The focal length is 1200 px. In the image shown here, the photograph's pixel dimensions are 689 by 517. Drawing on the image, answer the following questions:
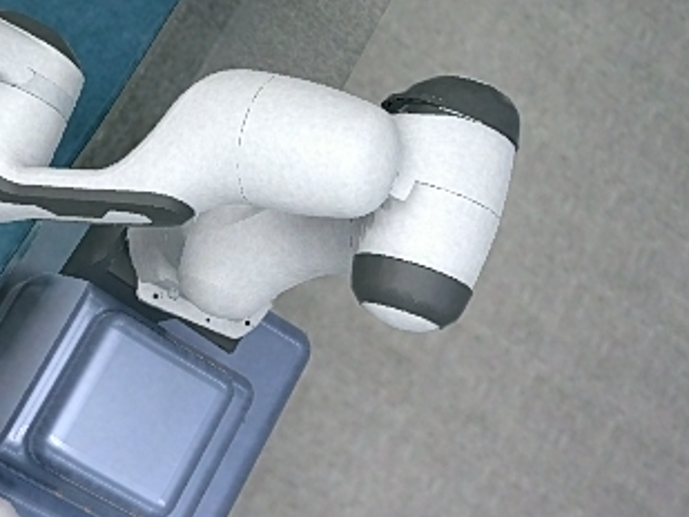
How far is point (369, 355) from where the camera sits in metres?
2.55

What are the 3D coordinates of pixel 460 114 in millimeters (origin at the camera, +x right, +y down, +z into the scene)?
(94, -117, 978)

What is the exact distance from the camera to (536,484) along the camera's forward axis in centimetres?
267.5

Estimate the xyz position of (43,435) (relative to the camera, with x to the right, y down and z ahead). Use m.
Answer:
(-0.381, 0.224, 1.498)

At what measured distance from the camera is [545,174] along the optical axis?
9.078 feet

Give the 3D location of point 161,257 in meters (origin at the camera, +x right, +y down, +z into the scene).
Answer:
(-0.229, -0.001, 1.492)

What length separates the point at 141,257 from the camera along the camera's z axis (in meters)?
1.54

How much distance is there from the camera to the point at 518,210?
2.73 meters

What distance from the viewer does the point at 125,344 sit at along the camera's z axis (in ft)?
5.06

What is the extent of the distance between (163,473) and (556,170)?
4.953 ft

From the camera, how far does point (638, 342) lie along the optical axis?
2820 mm

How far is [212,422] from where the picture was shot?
1.58 meters

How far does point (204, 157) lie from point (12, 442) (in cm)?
74.6

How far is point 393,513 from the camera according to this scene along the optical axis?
2.53m

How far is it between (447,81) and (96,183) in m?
0.30

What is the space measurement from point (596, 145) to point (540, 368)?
54.6 cm

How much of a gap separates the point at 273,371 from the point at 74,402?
642 mm

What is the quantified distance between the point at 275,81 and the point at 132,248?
65.6 centimetres
